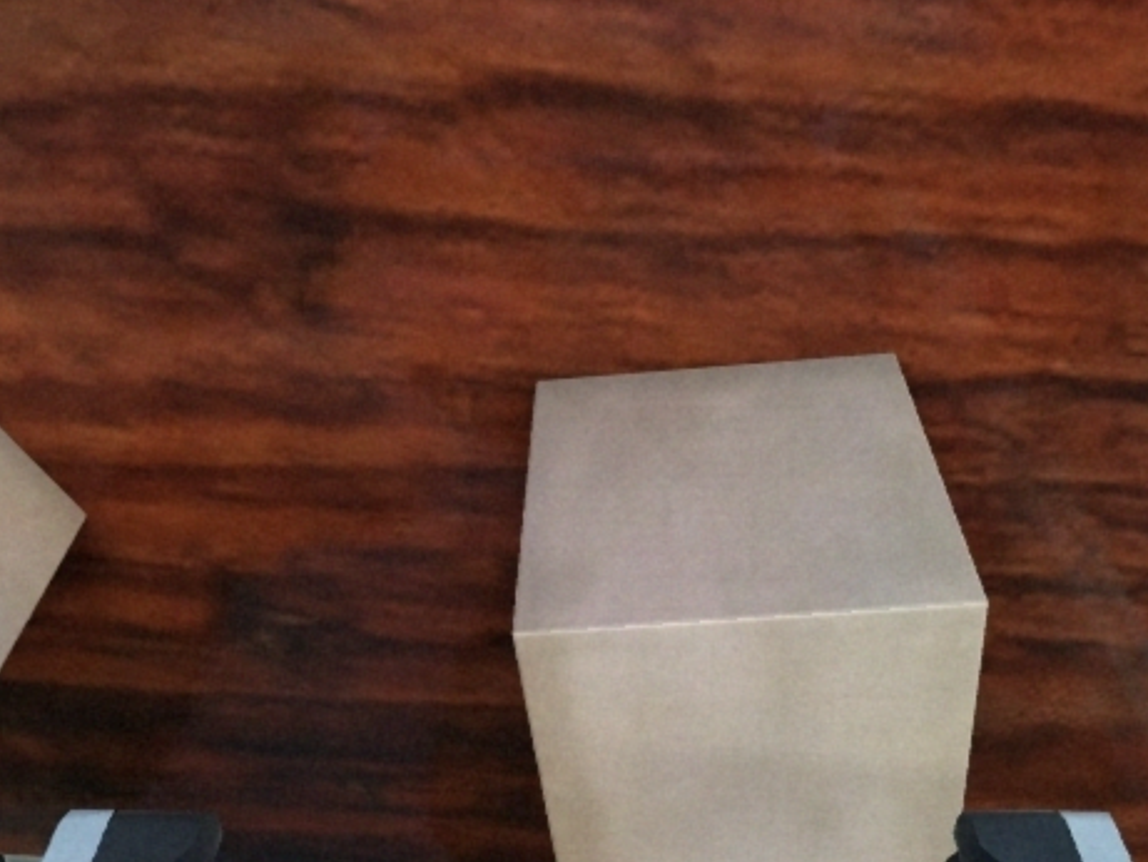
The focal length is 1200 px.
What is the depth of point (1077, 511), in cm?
20.9
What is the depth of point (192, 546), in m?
0.215
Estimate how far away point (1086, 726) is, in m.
0.241
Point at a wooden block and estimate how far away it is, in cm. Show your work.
Pixel: (725, 589)
Edge pixels: (515, 648), (985, 624)
Apparent size = sqrt((985 - 515)**2 + (648 - 624)**2) = 471 px
Real size ~ 5.7 cm
Distance = focal length * real size / apparent size = 1200 * 5.7 / 471 = 14.5 cm
